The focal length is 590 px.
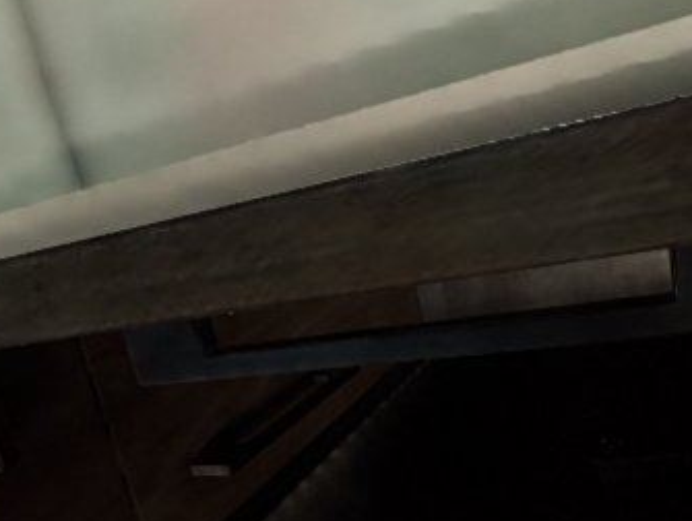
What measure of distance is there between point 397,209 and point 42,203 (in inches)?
4.16

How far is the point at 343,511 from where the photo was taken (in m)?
0.55

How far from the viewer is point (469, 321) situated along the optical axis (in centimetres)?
16.8

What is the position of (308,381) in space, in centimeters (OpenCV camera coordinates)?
(-3.3, 12.3, 57.1)

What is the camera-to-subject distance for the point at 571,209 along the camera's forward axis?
8.3cm

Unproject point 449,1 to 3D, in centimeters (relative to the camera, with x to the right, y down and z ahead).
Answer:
(3.4, -7.8, 19.3)

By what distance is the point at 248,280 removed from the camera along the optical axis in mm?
109

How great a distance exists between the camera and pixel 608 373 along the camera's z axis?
0.85 meters

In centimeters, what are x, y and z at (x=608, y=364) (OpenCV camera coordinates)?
(40.3, 16.3, 84.9)

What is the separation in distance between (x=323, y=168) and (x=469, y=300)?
845mm

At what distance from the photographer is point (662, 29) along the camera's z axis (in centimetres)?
9.4

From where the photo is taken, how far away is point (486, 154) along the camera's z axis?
3.42 inches

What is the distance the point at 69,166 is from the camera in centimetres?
26.9

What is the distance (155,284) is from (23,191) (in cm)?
15.9

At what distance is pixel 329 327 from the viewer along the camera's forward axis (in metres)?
0.62
